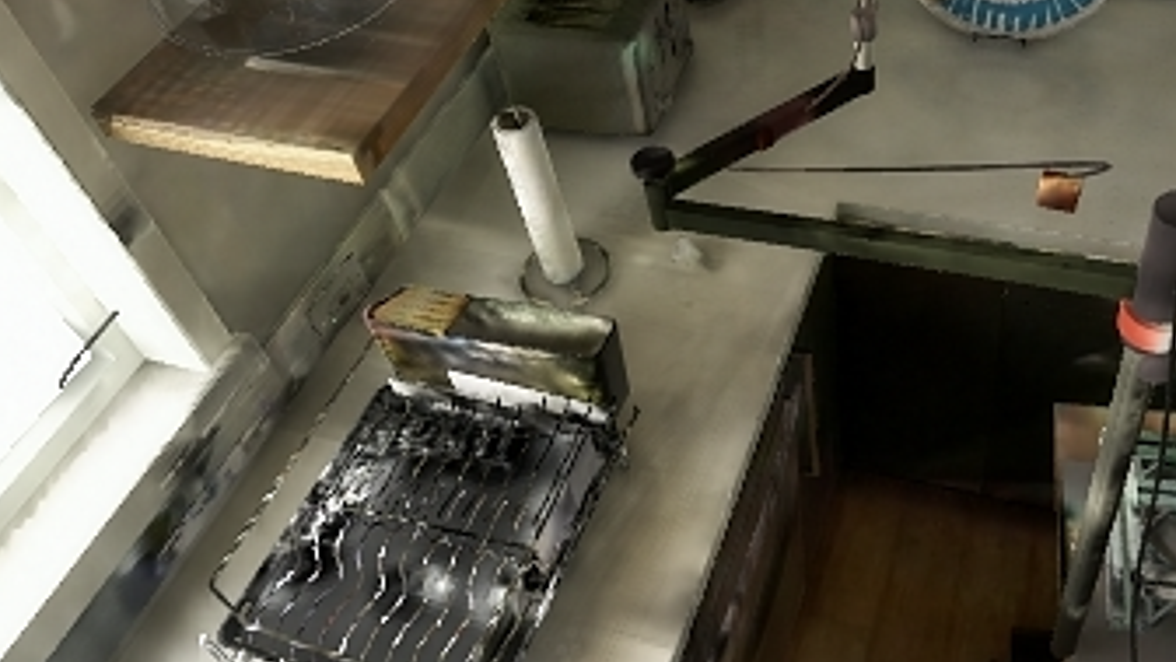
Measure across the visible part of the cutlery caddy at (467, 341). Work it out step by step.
Actual size ≈ 33.6 cm
Edge pixels: (367, 325), (625, 368)
Apparent size = √((625 − 367)² + (368 − 325)²) = 262 px
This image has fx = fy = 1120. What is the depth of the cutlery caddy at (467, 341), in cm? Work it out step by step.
Distance from the camera = focal length × actual size ÷ apparent size = 1120 × 33.6 ÷ 262 = 143.6 cm
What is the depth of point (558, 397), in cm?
138.5
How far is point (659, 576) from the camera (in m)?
1.325
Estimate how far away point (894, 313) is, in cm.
191.5
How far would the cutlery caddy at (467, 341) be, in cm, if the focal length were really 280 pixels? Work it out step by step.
Distance from the camera = focal length × actual size ÷ apparent size = 280 × 33.6 ÷ 262 = 35.9 cm
